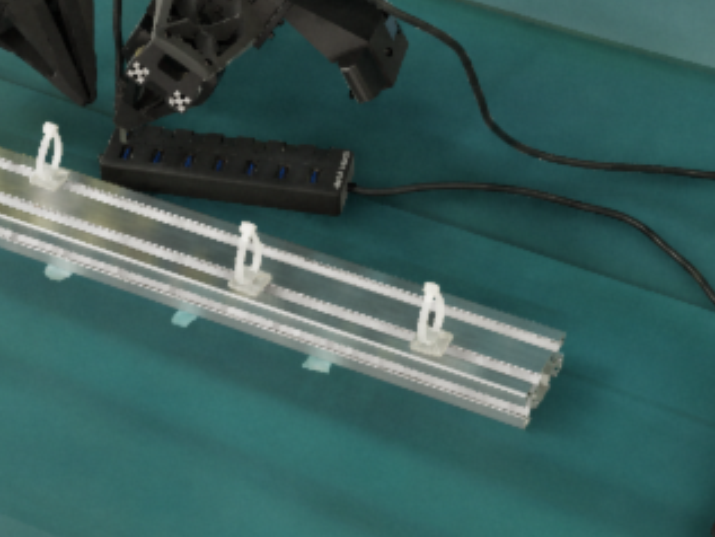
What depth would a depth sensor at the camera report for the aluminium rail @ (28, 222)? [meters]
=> ~1.35 meters
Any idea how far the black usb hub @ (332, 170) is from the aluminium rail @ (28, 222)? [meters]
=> ~0.20 meters
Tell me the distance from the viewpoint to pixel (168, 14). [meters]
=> ~1.28 meters
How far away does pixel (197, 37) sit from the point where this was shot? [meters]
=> ~1.30 meters
